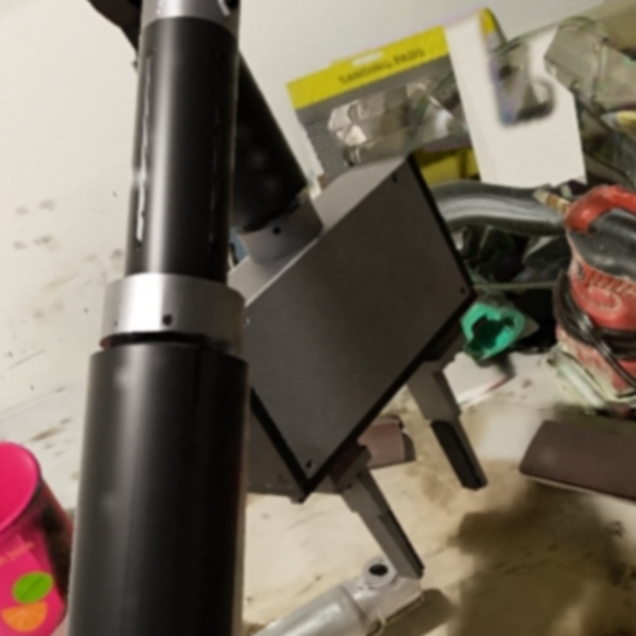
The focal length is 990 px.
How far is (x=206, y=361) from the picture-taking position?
306 mm

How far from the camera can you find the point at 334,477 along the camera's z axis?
42.8 cm

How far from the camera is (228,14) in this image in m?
0.351

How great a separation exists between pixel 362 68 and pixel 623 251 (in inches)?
12.38

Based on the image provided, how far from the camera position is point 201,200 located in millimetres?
328

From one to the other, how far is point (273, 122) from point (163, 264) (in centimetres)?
12.2

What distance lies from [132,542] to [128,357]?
0.182 feet

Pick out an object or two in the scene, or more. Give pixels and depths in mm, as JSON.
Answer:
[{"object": "red sander", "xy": [623, 336], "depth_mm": 655}]

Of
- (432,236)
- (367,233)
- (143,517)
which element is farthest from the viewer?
(432,236)

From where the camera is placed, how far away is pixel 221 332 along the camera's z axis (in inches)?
12.41

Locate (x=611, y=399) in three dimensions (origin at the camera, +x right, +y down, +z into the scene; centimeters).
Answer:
(21.0, 5.8, 69.7)

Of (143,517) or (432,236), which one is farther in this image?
(432,236)

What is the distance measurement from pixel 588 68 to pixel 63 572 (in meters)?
0.548

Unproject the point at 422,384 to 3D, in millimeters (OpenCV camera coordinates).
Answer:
(53, 34, 499)

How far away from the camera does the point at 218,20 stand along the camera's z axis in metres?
0.349

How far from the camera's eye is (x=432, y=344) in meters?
0.474

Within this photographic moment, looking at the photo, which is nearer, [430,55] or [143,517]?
[143,517]

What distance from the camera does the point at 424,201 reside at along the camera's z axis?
476 mm
